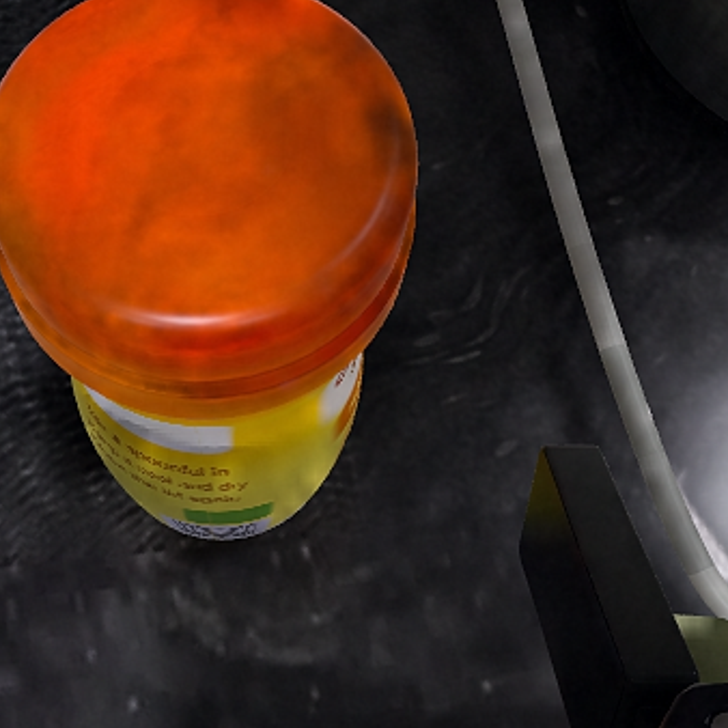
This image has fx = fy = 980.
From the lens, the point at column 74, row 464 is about 30.1 cm away.
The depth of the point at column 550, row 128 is 32.8 cm.
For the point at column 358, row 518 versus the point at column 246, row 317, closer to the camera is the point at column 246, row 317.
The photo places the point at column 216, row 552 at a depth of 29.7 cm.
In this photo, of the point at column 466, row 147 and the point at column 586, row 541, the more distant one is the point at column 466, row 147.
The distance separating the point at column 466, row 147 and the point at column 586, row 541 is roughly 26.1 cm.
